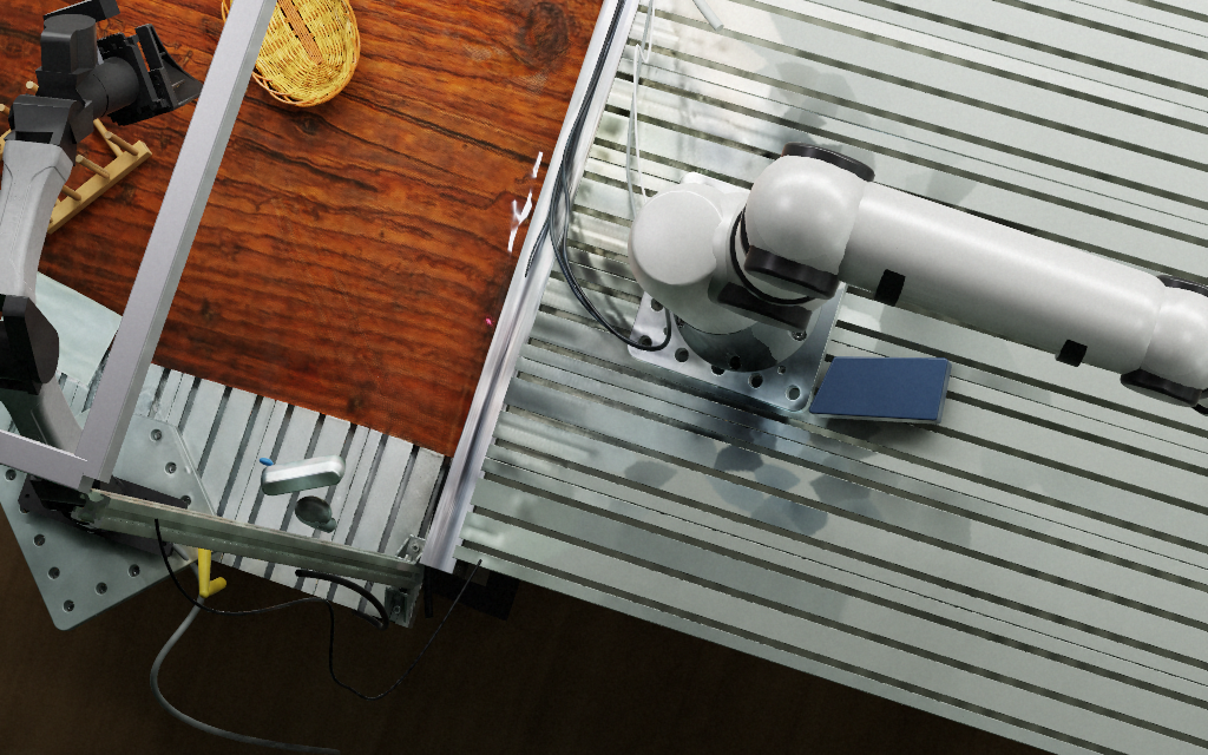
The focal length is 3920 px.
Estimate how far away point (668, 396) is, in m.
4.39
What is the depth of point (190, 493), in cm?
456.4
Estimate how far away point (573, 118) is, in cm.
446.3
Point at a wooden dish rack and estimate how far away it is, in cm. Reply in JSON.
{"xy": [118, 166], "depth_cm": 464.0}
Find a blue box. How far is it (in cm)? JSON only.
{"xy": [853, 394], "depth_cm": 430.9}
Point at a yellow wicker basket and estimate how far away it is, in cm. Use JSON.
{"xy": [300, 84], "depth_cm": 461.0}
